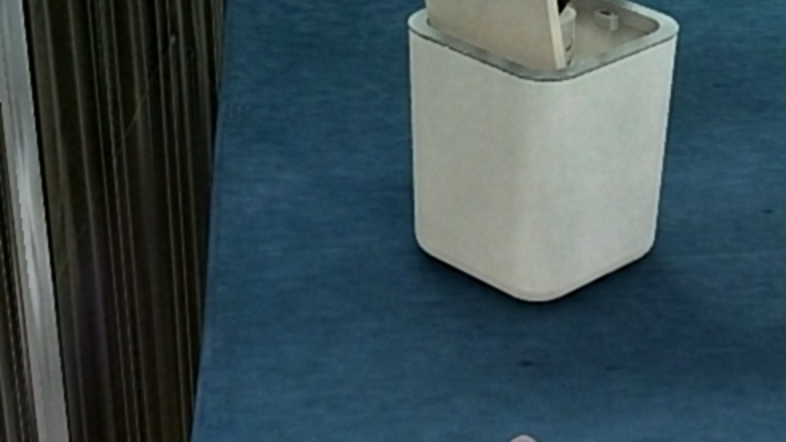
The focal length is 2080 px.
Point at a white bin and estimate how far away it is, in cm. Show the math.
Position in the image: (497, 199)
Endpoints: (411, 98), (669, 106)
Size in the image = sqrt((669 - 411)^2 + (106 - 98)^2) = 258 px
Real size ≈ 16.7 cm
Distance from the camera = focal length * real size / size in the image = 2080 * 16.7 / 258 = 134.6 cm
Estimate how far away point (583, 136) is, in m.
1.300
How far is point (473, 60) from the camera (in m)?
1.291
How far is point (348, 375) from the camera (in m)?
1.279
